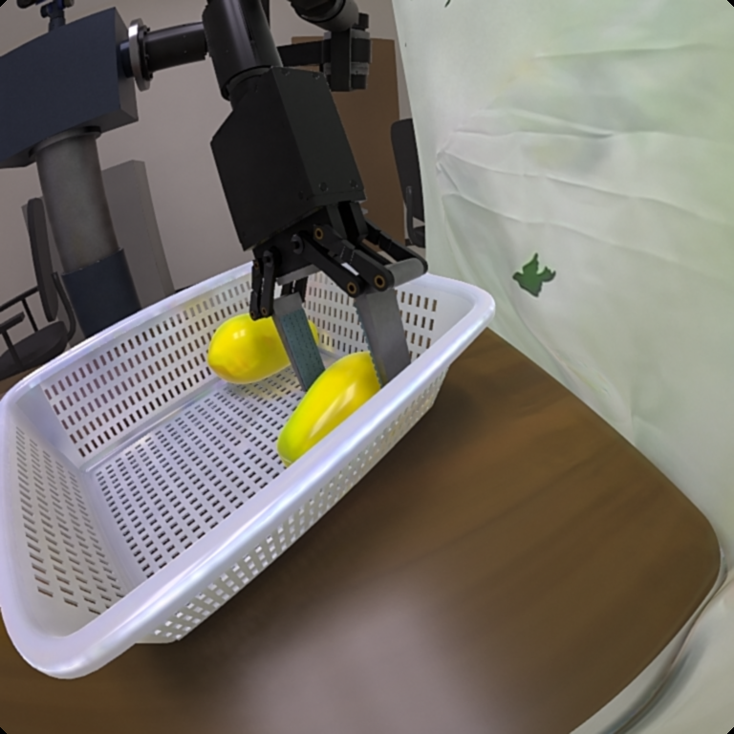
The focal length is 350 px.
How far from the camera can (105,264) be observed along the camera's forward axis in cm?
54.5

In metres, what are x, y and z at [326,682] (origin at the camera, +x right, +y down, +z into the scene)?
(-0.021, 0.162, 0.130)

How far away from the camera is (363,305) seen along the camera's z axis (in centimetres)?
18.7

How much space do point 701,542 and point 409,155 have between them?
6.019 feet

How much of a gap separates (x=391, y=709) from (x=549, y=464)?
7.86 inches

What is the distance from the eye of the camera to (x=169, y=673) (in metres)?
0.124

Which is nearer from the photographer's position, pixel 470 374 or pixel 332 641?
pixel 332 641

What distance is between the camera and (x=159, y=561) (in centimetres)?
17.9

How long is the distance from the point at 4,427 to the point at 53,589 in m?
0.138

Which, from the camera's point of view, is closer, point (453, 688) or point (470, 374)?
point (453, 688)

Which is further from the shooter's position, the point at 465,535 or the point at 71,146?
the point at 71,146

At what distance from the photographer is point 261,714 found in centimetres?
11.2

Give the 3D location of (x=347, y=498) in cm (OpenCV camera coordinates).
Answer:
(-1.4, 9.1, 23.3)

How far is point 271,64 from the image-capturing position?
0.164 meters

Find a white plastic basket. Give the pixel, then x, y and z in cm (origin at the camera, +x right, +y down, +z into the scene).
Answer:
(27, 430), at (-26.7, 5.0, 18.4)

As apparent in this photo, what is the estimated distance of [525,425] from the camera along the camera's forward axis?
0.903 ft

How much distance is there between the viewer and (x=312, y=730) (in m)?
0.107

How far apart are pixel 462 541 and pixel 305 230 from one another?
8.40 inches
